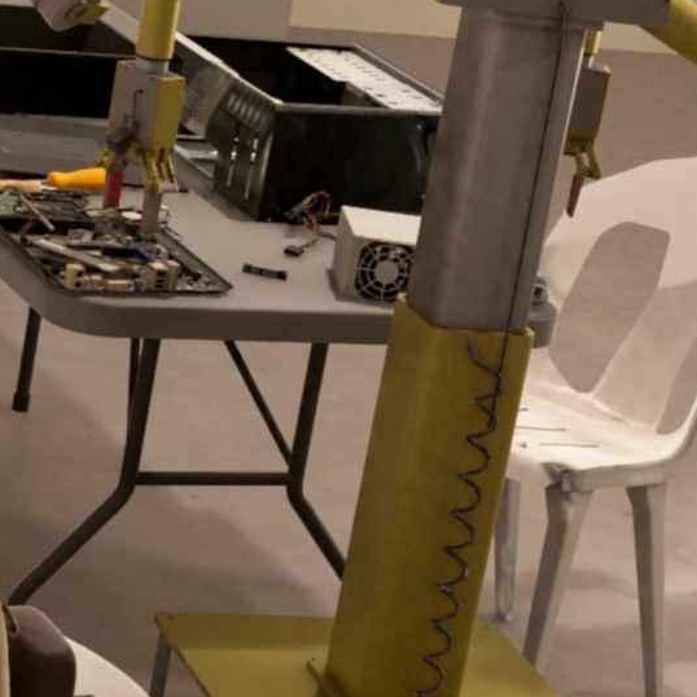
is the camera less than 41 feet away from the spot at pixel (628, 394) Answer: Yes.
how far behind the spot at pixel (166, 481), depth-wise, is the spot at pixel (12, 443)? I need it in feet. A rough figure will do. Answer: Roughly 4 feet.
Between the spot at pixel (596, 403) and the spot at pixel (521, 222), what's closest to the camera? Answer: The spot at pixel (521, 222).
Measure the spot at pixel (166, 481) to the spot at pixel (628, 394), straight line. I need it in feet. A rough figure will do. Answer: Roughly 3 feet.
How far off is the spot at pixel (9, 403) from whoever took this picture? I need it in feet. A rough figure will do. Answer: Roughly 20 feet.
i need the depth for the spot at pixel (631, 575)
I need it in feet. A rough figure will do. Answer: Roughly 19 feet.
